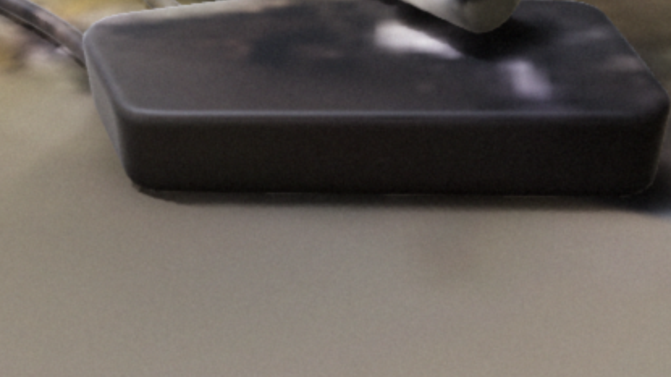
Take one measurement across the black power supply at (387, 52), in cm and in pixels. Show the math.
Real size ~ 14.7 cm
Endpoints: (84, 49), (638, 56)
Size in pixels = sqrt((638 - 84)**2 + (56 - 49)**2) = 554 px
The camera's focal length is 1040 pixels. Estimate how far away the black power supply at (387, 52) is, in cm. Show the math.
Depth = focal length * real size / size in pixels = 1040 * 14.7 / 554 = 27.6 cm
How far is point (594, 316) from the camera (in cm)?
23.0
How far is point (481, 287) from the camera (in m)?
0.239
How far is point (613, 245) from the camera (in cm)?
24.8
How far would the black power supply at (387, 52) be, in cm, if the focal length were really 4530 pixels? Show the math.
Depth = focal length * real size / size in pixels = 4530 * 14.7 / 554 = 120.2 cm
